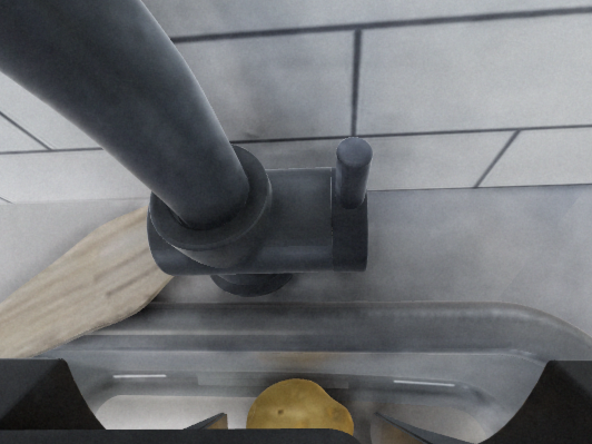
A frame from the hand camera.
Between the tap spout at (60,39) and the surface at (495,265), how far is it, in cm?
12.8 cm.
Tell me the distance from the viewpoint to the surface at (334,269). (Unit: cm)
9.7 cm.
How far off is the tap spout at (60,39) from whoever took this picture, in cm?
3.8 cm.
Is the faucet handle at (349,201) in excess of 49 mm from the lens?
Yep.
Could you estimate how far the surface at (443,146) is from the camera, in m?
0.101 m.
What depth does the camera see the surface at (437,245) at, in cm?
12.0 cm.
